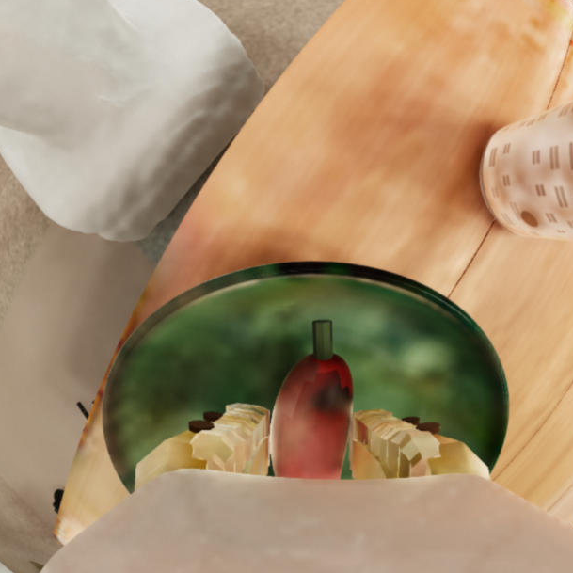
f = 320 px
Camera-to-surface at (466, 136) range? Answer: approx. 14.5 cm
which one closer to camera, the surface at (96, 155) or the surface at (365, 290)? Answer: the surface at (365, 290)
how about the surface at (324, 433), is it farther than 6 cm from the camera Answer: yes
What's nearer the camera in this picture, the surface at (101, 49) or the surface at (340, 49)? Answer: the surface at (340, 49)
